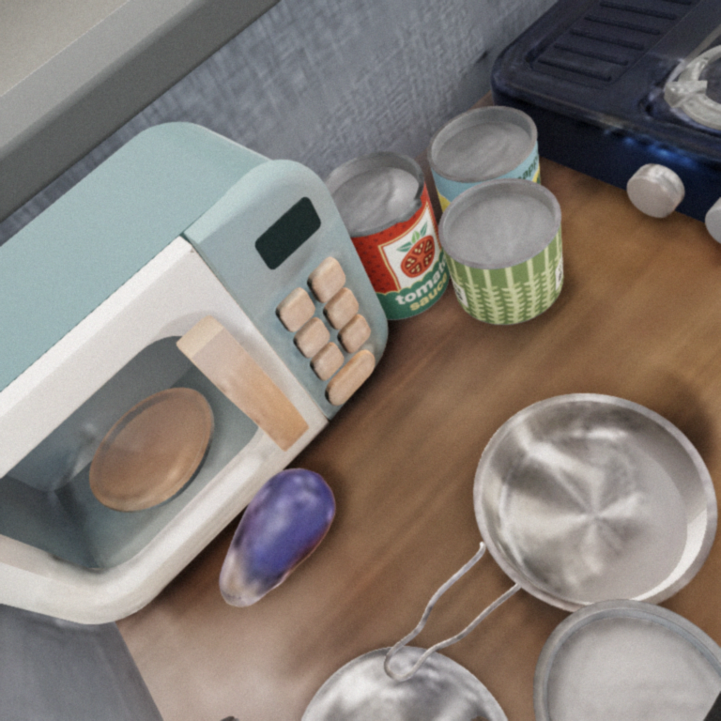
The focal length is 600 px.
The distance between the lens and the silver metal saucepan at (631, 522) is 26.9 centimeters.
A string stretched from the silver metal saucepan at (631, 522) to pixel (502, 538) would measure 5.7 centimeters.
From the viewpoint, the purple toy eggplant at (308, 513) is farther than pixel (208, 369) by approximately 3.9 centimeters.
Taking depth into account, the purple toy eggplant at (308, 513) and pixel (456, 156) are 22.9 centimeters apart.
